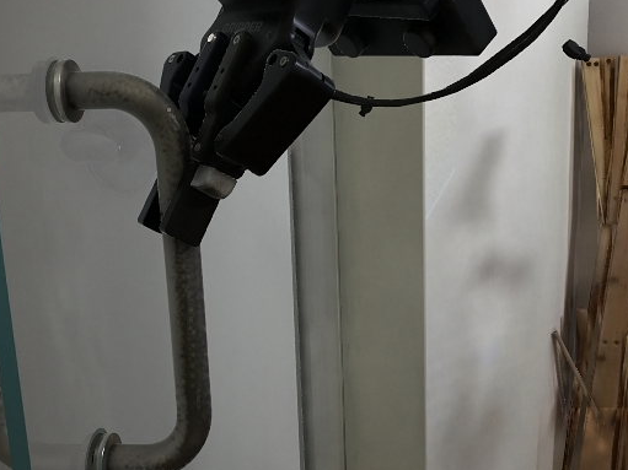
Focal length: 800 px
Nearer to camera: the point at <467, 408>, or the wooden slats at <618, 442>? Closer: the point at <467, 408>
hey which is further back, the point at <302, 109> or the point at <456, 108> I'd go with the point at <456, 108>.
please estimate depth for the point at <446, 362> 112.6 cm from the camera.
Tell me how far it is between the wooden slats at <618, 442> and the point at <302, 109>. Looks like 151.1 cm.
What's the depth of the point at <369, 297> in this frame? Approximately 108.7 cm.
